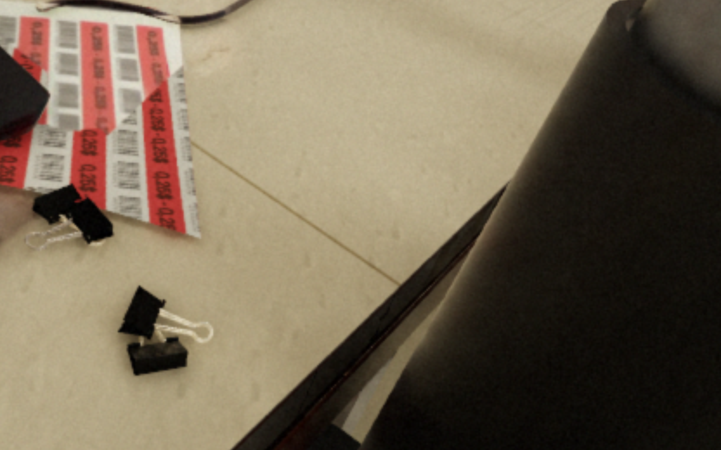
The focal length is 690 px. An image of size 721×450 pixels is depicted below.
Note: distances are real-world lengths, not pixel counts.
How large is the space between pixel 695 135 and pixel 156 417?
237 mm

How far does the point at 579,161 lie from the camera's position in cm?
23.2

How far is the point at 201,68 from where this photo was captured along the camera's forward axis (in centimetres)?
55.5

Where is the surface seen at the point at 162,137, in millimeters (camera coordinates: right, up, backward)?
(-136, 60, -462)

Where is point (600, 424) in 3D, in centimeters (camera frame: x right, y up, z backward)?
(8.1, -6.8, -24.1)

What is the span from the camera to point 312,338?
36.8 centimetres

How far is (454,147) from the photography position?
0.58 metres

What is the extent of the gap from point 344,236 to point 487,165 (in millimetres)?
186

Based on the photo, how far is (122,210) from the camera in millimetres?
389

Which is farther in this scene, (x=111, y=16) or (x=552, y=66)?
(x=552, y=66)

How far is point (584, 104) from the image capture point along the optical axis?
23.4 cm

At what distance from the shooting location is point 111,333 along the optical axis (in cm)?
32.7

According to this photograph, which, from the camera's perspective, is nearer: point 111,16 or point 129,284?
point 129,284

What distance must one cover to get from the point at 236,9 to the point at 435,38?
229mm

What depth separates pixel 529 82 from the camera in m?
0.75

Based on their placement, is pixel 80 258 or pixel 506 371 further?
pixel 80 258

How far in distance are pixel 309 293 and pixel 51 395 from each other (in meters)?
0.15

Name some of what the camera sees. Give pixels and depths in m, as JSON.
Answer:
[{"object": "loose binder clip", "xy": [142, 317], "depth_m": 0.329}]
